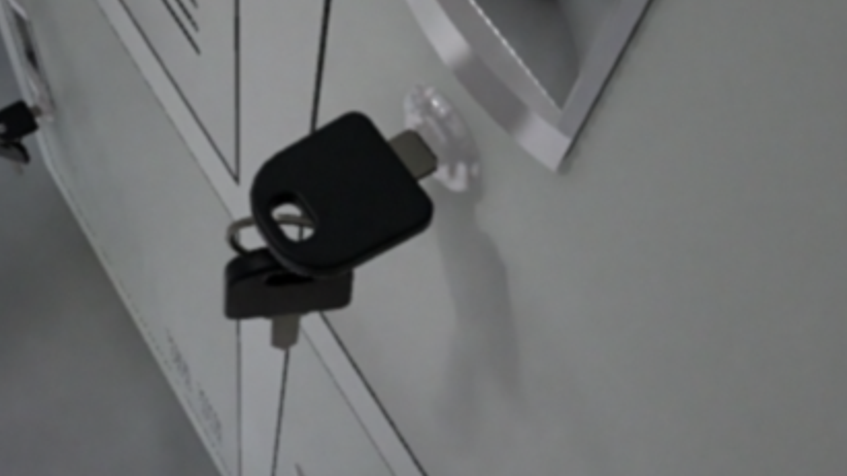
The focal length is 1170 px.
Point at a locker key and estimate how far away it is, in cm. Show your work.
Position in the image: (347, 207)
Opposite edges: (263, 164), (361, 265)
Size in the image = sqrt((361 - 263)**2 + (265 - 164)**2) = 141 px
Actual size ~ 2.2 cm
Distance from the camera = focal length * actual size / size in the image = 1170 * 2.2 / 141 = 18.3 cm
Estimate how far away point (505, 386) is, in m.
0.217
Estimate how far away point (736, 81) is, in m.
0.117
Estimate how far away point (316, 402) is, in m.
0.383
